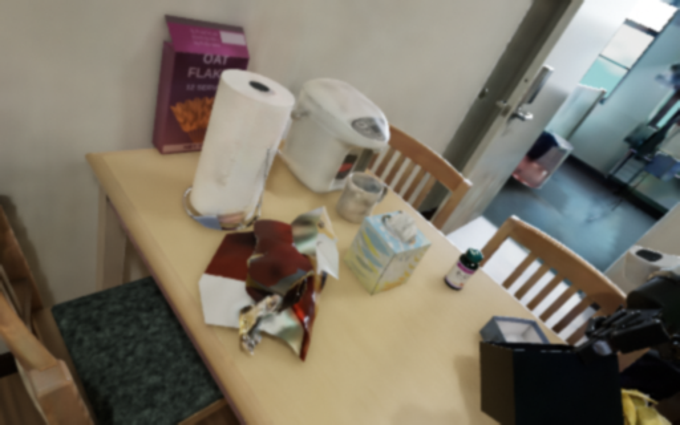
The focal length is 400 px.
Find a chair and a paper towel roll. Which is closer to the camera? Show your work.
Chair: pixel (407, 148), depth ≈ 139.4 cm
Paper towel roll: pixel (229, 142), depth ≈ 75.1 cm
Comparison: 75.1 < 139.4
Answer: paper towel roll
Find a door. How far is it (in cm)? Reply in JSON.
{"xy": [594, 27], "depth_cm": 195.4}
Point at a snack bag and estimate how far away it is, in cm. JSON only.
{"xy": [279, 253], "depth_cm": 68.3}
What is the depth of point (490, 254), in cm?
124.3
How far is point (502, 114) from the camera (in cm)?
192.9
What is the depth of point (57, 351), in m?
0.855
